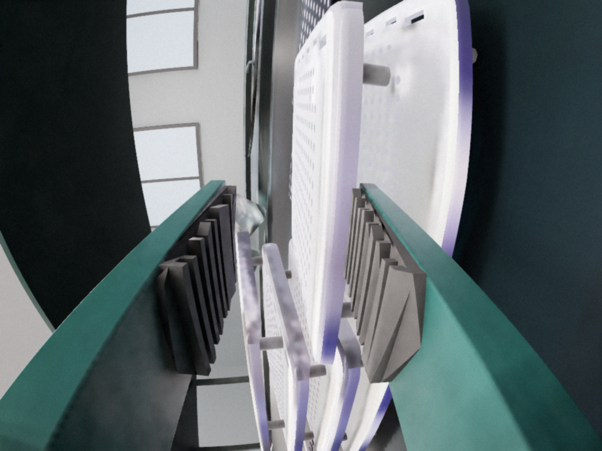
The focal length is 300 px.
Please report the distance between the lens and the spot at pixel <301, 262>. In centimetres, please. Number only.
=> 14
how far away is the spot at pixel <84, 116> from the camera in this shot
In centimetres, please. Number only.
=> 73
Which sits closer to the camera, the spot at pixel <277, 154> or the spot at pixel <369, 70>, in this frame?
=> spot at pixel <369, 70>
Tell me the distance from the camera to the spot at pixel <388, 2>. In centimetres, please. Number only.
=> 12
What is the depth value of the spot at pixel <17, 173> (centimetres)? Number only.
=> 43
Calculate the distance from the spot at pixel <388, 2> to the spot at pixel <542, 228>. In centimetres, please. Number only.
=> 13
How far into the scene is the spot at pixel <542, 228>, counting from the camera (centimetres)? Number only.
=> 6
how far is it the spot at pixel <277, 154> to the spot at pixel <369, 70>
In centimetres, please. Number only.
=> 44
